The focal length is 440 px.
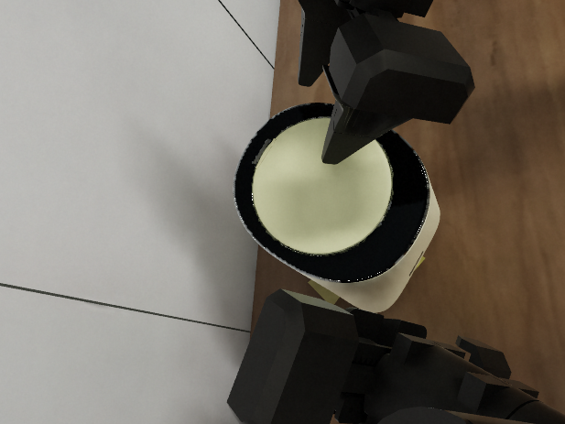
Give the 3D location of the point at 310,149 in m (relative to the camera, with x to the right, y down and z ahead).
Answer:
(0.021, -0.045, 0.309)

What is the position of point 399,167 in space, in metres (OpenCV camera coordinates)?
(0.080, -0.031, 0.292)

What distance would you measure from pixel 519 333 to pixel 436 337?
73mm

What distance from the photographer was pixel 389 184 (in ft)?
0.951

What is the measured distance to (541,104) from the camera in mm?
443

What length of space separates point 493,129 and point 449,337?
0.223m

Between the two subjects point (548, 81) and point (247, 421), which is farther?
point (548, 81)

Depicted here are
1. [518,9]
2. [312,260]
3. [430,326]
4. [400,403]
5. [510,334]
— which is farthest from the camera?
[518,9]

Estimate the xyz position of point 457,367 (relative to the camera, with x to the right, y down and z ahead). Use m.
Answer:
(0.083, 0.073, 0.207)

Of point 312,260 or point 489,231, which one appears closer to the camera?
point 312,260

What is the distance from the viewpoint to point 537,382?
0.372 metres

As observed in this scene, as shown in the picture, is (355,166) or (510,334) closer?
(355,166)

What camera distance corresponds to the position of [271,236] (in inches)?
11.99

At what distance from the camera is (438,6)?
54.2 centimetres

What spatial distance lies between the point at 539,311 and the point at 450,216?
4.70 inches

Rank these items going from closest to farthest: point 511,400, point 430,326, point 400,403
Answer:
point 511,400
point 400,403
point 430,326

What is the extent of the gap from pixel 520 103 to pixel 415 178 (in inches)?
9.96

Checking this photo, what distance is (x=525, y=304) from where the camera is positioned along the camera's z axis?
394 mm

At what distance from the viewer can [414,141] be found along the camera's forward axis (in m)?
0.498

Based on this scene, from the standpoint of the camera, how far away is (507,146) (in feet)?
1.462

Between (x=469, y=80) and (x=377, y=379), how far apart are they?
151 mm

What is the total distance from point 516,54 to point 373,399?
1.407ft

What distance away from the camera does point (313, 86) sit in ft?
1.953
